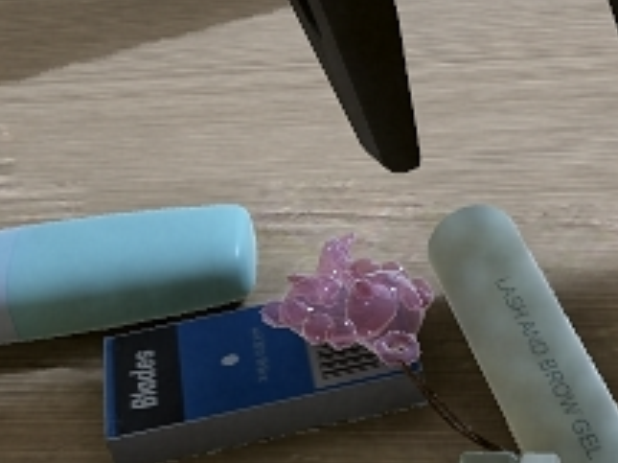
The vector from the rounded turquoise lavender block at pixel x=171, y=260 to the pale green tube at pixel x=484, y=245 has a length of 5.6 cm.
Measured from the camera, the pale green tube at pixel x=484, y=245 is 24.8 cm away.
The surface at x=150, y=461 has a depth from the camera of 24.0 cm.
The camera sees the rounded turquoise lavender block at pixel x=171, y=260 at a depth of 26.7 cm.
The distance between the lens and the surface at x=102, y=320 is 26.9 cm.
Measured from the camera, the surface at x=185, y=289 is 26.6 cm away.
